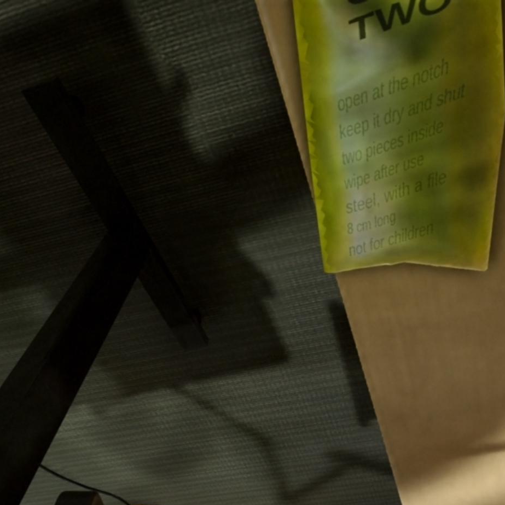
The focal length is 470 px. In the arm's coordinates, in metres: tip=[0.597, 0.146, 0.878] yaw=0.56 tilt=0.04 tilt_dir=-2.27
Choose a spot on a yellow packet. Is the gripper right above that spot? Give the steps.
Yellow packet: pixel (401, 181)
Going straight down, the gripper lands at: (315, 3)
Gap right in the image ≈ 0.027 m
Gap up in the image ≈ 0.036 m, after correcting for the viewing angle (in raw pixels, the point is below the landing spot)
Image right, in the arm's axes = (cos(yaw), sin(yaw)) = (cos(0.56), sin(0.56)) = (0.847, 0.531)
Image up, in the arm's axes = (-sin(yaw), cos(yaw)) = (-0.531, 0.847)
Move = gap right · image right + gap up · image up = 0.027 · (0.847, 0.531) + 0.036 · (-0.531, 0.847) = (0.004, 0.045) m
New position = tip + move = (0.597, 0.146) + (0.004, 0.045) = (0.601, 0.191) m
Length of the move = √(0.004² + 0.045²) = 0.045 m
Lined up (within 0.02 m)? 0.045 ≥ 0.02, so no
